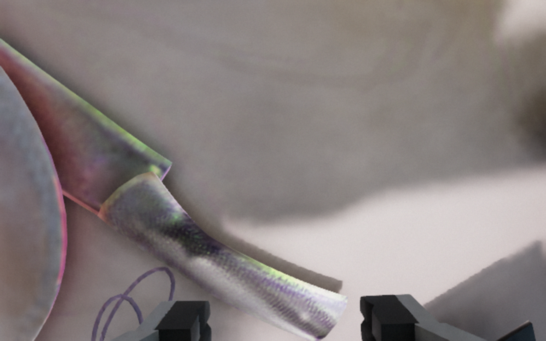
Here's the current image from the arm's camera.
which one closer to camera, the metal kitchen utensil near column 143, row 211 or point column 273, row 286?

metal kitchen utensil near column 143, row 211

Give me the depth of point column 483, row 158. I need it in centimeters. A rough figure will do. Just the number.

14

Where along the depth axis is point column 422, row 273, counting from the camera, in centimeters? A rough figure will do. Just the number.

15

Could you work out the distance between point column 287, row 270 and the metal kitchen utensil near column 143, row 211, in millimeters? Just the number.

75

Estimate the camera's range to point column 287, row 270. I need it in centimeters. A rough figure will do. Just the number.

13

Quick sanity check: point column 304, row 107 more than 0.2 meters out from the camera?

No.

